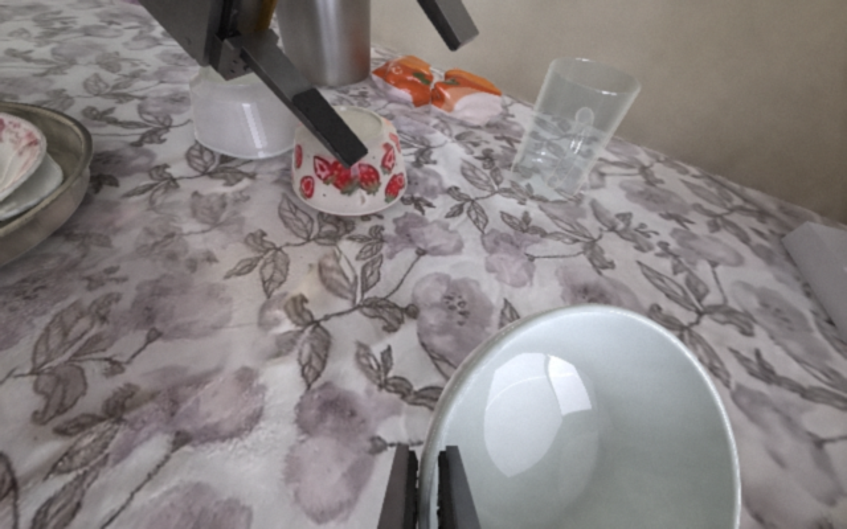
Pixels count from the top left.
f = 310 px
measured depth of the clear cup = 294 mm.
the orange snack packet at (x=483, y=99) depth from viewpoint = 439 mm.
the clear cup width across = 77 mm.
